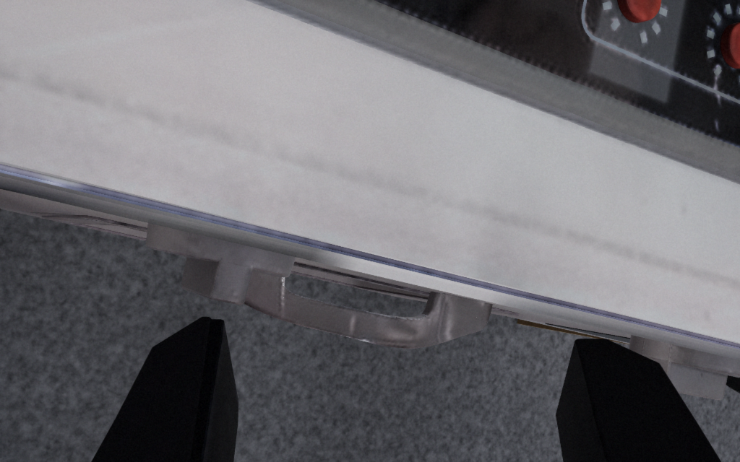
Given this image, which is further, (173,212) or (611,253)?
(611,253)

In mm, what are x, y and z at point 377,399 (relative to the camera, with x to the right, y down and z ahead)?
(8, 180, 911)

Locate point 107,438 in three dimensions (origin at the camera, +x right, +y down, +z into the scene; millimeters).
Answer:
(-34, 27, 111)

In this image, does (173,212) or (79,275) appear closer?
(173,212)

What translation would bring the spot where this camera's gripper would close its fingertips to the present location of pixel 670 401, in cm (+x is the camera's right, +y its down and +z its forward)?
(3.7, 0.1, -1.7)

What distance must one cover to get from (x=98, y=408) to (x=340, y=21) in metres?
0.68

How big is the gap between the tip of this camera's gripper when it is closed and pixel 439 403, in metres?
0.83

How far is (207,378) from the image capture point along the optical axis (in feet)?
0.39

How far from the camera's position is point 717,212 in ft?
0.77

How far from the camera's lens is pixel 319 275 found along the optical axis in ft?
1.86

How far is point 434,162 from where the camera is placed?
19.3 cm

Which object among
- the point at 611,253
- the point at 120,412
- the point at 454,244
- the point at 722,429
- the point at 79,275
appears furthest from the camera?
the point at 722,429

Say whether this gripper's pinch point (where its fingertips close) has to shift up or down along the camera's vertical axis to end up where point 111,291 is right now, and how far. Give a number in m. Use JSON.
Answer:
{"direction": "down", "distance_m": 0.033}

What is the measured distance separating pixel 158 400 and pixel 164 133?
0.07 meters

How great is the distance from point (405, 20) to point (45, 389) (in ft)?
2.21

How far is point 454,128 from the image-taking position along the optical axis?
19.5 centimetres

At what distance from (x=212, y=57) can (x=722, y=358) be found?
0.21m

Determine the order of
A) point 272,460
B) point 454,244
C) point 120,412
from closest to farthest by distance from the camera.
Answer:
point 120,412, point 454,244, point 272,460

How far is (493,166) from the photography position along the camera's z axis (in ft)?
0.66

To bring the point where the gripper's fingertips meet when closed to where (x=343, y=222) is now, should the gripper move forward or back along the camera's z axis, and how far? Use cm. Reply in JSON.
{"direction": "forward", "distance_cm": 4.8}

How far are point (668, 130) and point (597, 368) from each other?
115 millimetres

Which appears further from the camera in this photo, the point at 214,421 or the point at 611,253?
the point at 611,253

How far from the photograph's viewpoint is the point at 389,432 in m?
0.92

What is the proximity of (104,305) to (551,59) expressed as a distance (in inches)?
25.80

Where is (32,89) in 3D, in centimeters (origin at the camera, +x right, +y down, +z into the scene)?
(-6.1, -2.6, 15.4)

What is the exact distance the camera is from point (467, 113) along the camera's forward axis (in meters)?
0.20

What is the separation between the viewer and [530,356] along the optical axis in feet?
3.29
